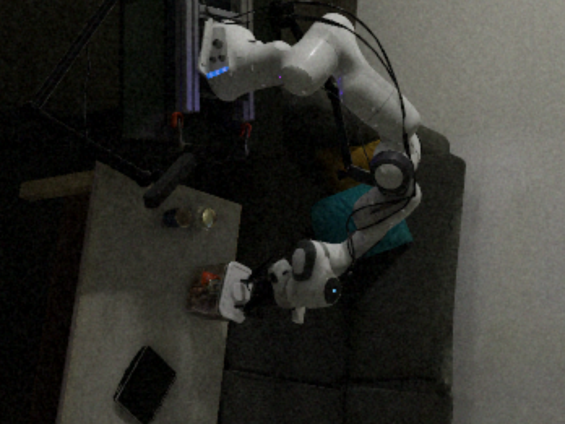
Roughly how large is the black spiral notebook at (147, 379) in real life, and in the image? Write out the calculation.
Physical size ≈ 18.3 cm
Edge pixels: (128, 414), (160, 357)
Size in pixels = √((160 − 128)² + (414 − 357)²) = 65 px
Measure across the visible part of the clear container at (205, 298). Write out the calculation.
Physical size ≈ 15.5 cm
Edge pixels: (204, 266), (208, 319)
Size in pixels = √((208 − 204)² + (319 − 266)²) = 53 px
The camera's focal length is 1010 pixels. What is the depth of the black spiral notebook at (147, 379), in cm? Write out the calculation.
Distance = focal length × physical size ÷ size in pixels = 1010 × 18.3 ÷ 65 = 284.4 cm
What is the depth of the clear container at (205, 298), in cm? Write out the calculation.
Distance = focal length × physical size ÷ size in pixels = 1010 × 15.5 ÷ 53 = 295.4 cm
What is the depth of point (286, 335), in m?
3.32
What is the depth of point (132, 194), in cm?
290.7
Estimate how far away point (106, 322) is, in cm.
278.7
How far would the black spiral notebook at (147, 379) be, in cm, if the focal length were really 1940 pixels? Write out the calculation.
Distance = focal length × physical size ÷ size in pixels = 1940 × 18.3 ÷ 65 = 546.2 cm
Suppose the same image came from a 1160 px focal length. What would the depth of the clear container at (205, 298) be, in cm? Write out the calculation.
Distance = focal length × physical size ÷ size in pixels = 1160 × 15.5 ÷ 53 = 339.2 cm
